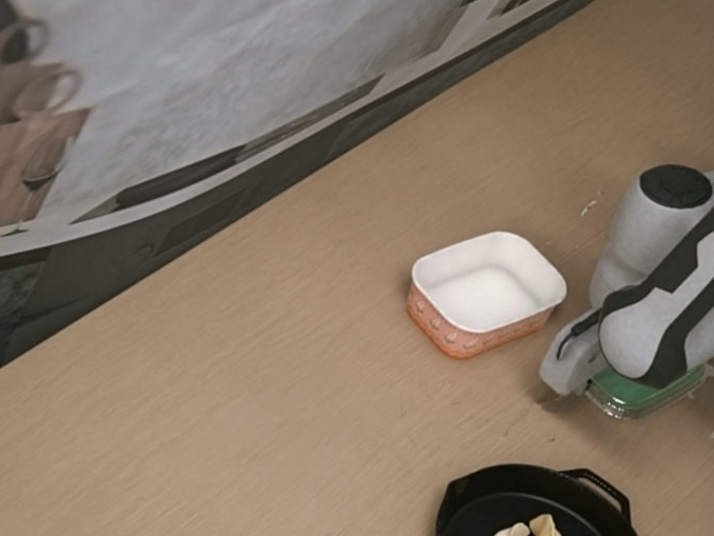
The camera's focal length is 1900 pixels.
Query: Tell me the distance from the viewpoint to the food container at x=487, y=280. (in feet) Tell me briefly.
Result: Around 6.9 feet.
Query: Please estimate how far the spot at pixel x=643, y=119 lies from the food container at x=487, y=280. (in feet) Tell me briefly.
Result: About 1.4 feet apart.
Query: how far away is the spot at pixel x=290, y=344 from the camera in this shot
(in feet) Answer in a sentence.
Result: The camera is 6.4 feet from the spot at pixel x=290, y=344.
Query: The spot at pixel x=504, y=117 or the spot at pixel x=577, y=384: which one is nearer the camera? Tell me briefly.
Result: Looks like the spot at pixel x=577, y=384.
Query: Is the spot at pixel x=516, y=132 further away from the camera than the spot at pixel x=503, y=437?
Result: Yes
Query: What's the distance from my viewpoint to the spot at pixel x=370, y=176, in feet? Answer in a sentence.
Result: It's about 7.2 feet away.
